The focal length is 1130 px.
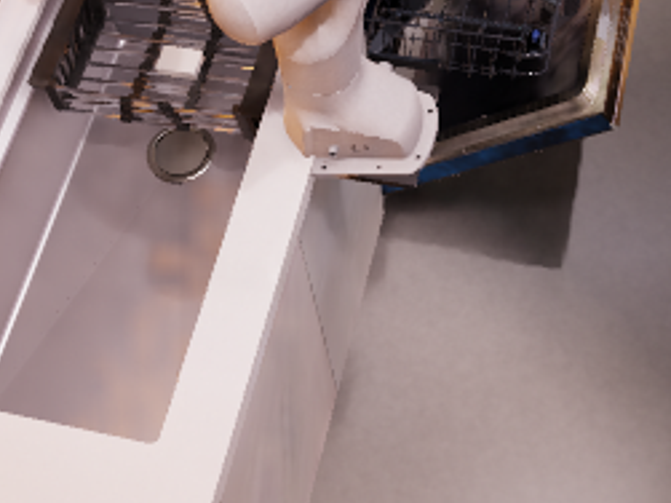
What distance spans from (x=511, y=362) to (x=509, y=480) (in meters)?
0.25

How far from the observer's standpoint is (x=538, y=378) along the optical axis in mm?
2315

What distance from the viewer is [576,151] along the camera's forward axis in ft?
8.42

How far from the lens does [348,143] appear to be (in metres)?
1.57

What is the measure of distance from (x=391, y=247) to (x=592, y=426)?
1.901 ft

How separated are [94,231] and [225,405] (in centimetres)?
53.9

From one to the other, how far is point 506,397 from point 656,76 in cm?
87.3

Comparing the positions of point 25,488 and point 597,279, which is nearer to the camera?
point 25,488

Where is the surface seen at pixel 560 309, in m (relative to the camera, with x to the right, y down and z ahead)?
(0.472, 0.121, 2.385)

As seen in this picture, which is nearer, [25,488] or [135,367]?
[25,488]

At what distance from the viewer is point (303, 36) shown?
1429mm

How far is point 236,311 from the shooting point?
149.8cm

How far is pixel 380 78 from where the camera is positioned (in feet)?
5.11

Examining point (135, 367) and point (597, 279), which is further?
point (597, 279)

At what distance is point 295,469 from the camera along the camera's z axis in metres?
1.95

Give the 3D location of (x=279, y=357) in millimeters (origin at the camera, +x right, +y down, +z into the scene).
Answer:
(-84, 158, 1683)

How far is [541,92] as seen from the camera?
82.53 inches
